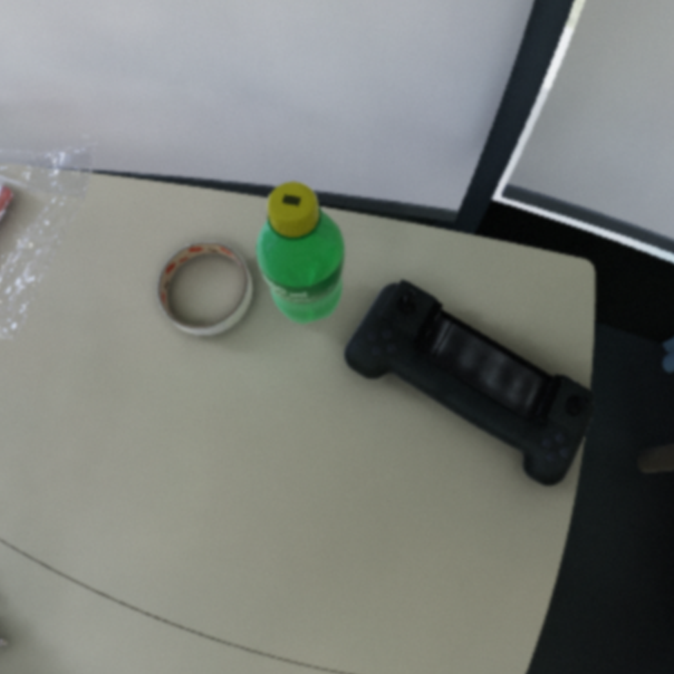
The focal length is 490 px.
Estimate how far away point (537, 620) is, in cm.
28.0
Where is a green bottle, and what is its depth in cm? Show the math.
Pixel: (319, 269)
Opposite edges: (263, 276), (344, 258)
Span in pixels = √((344 − 263)² + (276 − 258)²) = 83 px
Real span ≈ 5.5 cm
Distance from the camera = focal length × real span ÷ span in pixels = 490 × 5.5 ÷ 83 = 32.5 cm
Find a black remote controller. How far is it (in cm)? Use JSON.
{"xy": [404, 334], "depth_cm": 36.5}
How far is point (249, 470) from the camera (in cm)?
37.1
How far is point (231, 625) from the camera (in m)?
0.318
